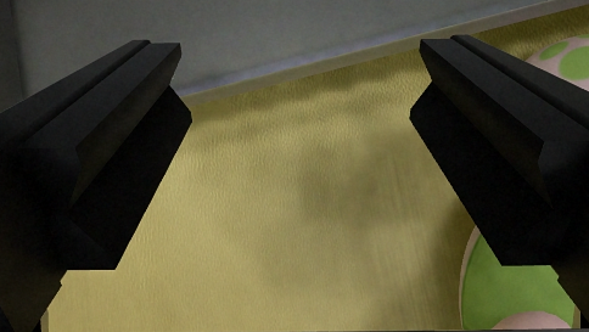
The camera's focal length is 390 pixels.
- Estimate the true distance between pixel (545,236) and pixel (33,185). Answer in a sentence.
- Taking depth into account, pixel (545,236) and pixel (33,185) are 7.2 cm apart.
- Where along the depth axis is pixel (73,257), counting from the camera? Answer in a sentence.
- From the viewpoint of this photo, pixel (73,257) is 5.9 cm away.
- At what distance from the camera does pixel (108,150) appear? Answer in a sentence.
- In this image, the depth of pixel (108,150) is roughly 6.3 cm.
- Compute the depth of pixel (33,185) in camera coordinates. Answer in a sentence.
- Pixel (33,185) sits 5.2 cm from the camera.
